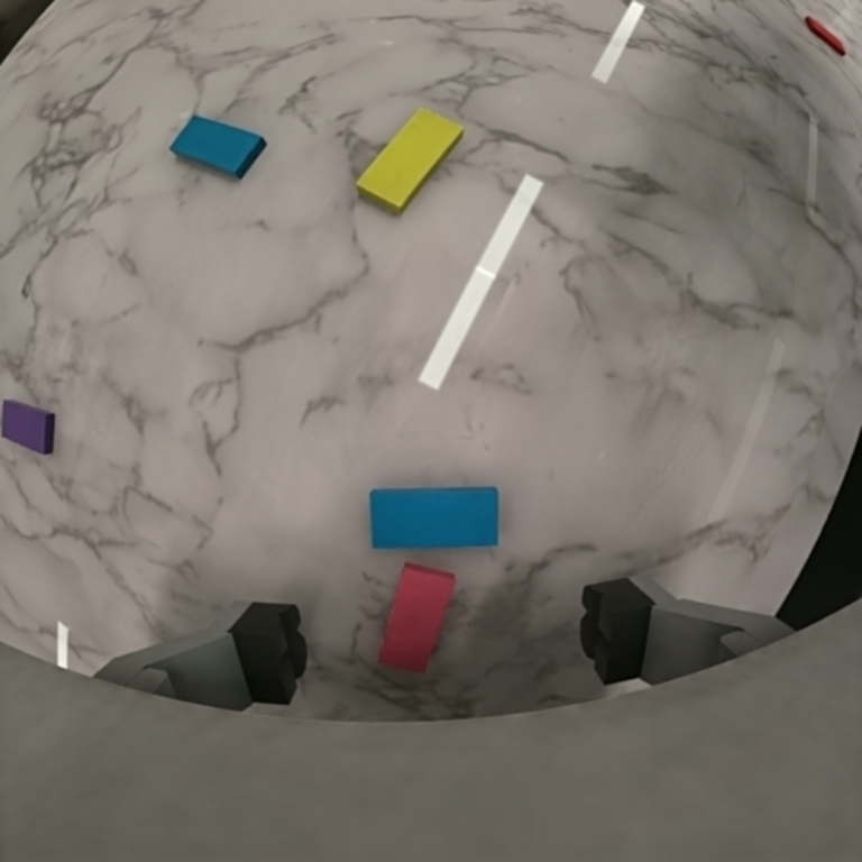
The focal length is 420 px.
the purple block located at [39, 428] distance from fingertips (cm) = 19.5
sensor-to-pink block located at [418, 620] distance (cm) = 14.2
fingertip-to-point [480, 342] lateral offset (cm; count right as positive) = 1.5
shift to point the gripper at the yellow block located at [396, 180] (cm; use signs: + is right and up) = -1.4, 12.8
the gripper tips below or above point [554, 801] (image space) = above
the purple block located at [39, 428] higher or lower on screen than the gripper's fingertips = higher
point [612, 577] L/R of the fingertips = right
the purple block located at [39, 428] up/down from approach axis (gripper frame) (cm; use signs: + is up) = 4.1
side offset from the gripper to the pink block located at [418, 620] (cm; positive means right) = -0.7
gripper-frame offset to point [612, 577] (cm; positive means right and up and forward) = 6.9, -1.9, 5.9
